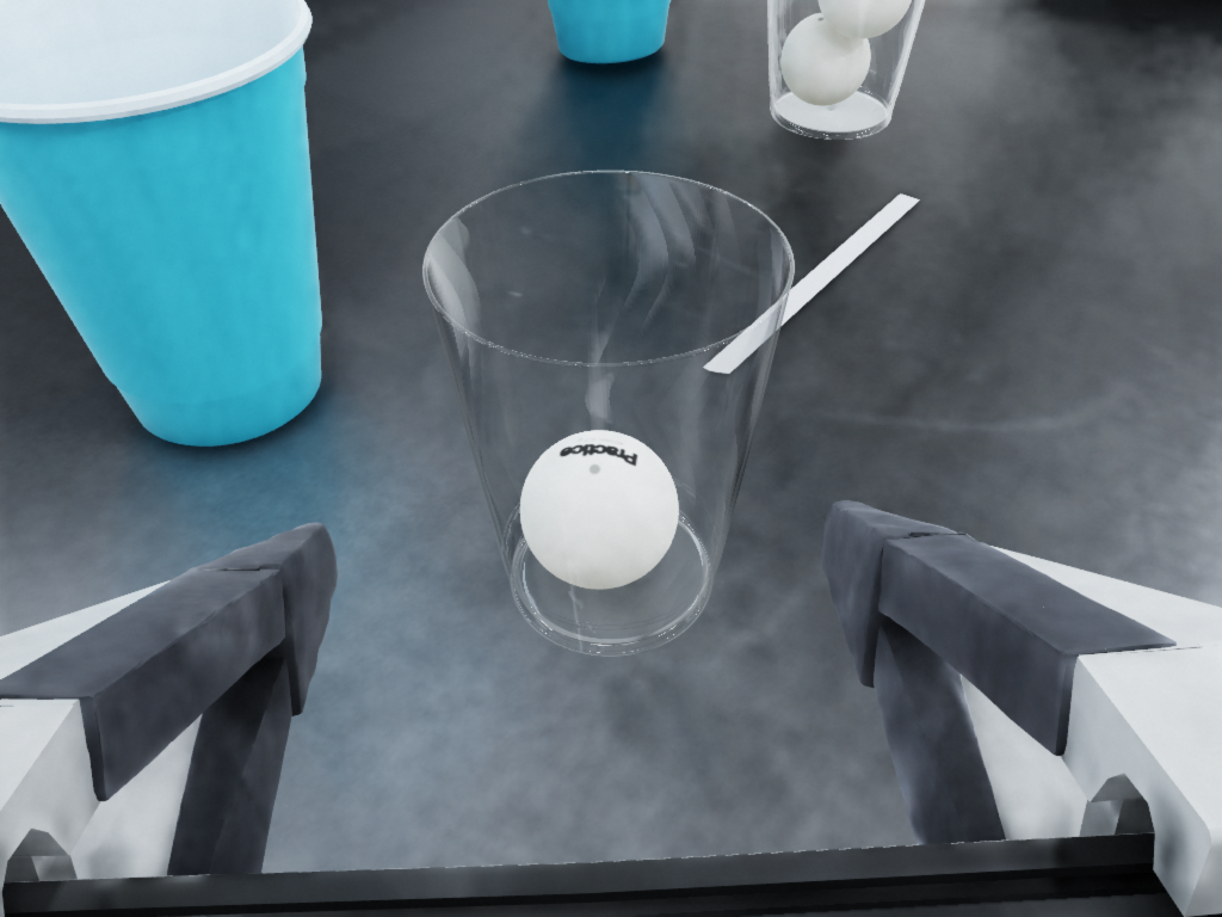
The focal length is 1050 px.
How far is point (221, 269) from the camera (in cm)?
27.2
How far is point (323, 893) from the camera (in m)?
0.09
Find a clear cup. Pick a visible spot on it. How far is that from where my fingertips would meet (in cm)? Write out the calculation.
Where the fingertips would meet: at (580, 529), depth ≈ 16.8 cm
Clear cup: at (569, 370), depth ≈ 18.8 cm
Forward = object depth - fingertip depth = 18.8 - 16.8 = 2.0 cm
Right of the fingertips ≈ -0.3 cm
Down from the fingertips ≈ -2.7 cm
Total distance = √(forward² + right² + down²) = √(2.0² + (-0.3)² + (-2.7)²) = 3.4 cm
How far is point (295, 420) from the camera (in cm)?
32.8
